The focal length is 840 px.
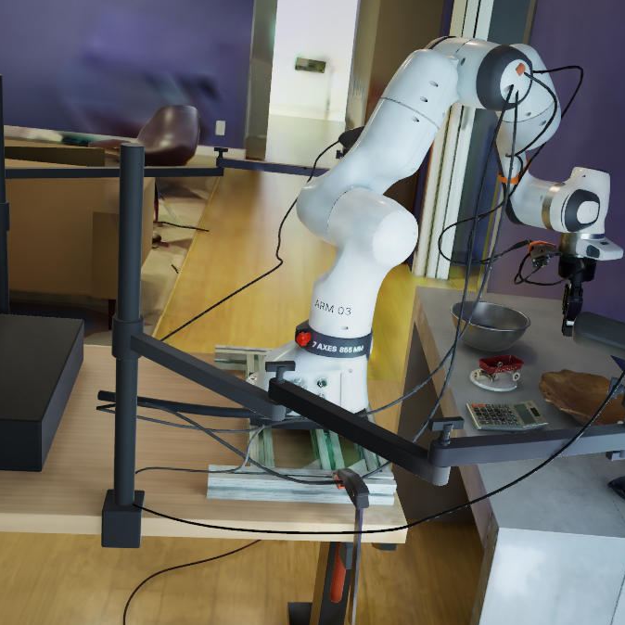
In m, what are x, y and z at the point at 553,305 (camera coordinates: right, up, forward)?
(0.692, 0.020, 2.416)

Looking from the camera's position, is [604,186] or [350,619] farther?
[604,186]

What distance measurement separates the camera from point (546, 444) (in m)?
0.87

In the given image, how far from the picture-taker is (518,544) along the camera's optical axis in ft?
4.42

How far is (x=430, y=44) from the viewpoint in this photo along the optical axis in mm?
1467

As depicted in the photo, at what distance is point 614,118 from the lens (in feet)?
7.23

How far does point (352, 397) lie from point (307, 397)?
523 mm

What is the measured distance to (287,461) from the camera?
4.640 ft

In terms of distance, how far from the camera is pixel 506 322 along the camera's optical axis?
212.0cm

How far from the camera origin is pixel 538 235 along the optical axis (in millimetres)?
2754

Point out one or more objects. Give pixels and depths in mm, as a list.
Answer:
- red cart (487, 365): 1820 mm
- silver calculator (489, 414): 1678 mm

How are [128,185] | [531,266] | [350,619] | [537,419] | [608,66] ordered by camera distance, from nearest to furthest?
[128,185] < [350,619] < [537,419] < [608,66] < [531,266]

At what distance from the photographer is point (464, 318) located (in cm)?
212.6

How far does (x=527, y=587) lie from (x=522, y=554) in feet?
0.21

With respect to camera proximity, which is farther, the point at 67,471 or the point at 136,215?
the point at 67,471

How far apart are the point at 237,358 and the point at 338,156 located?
64.3cm

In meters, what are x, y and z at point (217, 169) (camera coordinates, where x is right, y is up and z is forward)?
(-0.235, 0.355, 2.097)

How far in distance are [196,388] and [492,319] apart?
860 mm
